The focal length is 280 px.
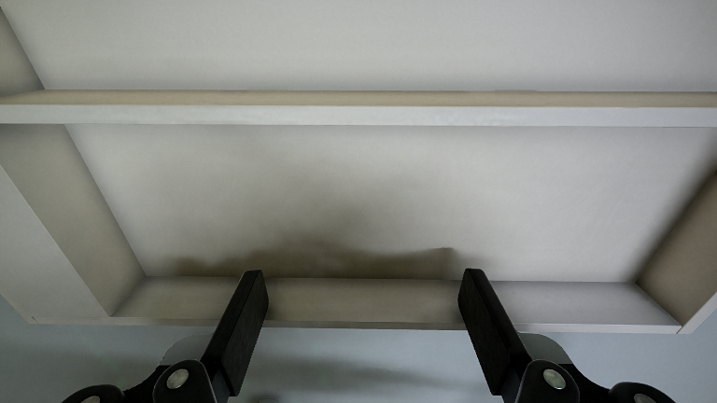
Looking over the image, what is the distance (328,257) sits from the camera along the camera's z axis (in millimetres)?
128

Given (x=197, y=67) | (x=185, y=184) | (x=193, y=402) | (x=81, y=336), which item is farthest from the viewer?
(x=81, y=336)

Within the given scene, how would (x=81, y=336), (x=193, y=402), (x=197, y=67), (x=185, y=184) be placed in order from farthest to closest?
(x=81, y=336)
(x=185, y=184)
(x=197, y=67)
(x=193, y=402)

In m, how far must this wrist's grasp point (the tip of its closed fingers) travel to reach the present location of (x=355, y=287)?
0.012

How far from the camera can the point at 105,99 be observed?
0.255 ft

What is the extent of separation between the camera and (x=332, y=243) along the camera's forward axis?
0.406ft

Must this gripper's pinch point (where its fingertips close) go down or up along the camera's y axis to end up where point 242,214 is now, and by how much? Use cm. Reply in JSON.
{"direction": "up", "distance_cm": 2.4}

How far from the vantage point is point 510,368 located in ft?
0.266

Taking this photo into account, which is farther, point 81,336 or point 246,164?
point 81,336

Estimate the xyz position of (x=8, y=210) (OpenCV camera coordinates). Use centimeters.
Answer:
(-11.2, 0.3, 8.9)

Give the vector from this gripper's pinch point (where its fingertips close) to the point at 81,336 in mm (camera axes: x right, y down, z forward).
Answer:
(-171, 53, 43)

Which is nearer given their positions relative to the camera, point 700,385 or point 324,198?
point 324,198

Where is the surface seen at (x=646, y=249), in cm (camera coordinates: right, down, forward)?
(12.7, 2.1, 12.3)

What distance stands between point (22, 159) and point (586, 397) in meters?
0.175

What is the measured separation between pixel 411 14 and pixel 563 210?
0.311ft

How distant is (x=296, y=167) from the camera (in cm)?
10.5

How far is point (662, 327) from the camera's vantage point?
0.373 ft

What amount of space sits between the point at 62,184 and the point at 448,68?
13.7 centimetres

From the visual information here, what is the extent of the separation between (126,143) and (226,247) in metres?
0.055

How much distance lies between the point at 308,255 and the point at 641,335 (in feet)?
0.643

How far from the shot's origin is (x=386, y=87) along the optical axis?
0.090 metres

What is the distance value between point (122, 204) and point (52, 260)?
0.092ft

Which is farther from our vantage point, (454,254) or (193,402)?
(454,254)

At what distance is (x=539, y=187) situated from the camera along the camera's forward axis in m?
0.108

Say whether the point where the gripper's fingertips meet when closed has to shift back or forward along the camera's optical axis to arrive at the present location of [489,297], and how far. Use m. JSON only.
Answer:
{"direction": "back", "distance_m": 0.030}

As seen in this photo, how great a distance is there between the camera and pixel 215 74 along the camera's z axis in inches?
3.50

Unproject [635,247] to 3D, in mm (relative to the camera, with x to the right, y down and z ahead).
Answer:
(121, 20, 122)
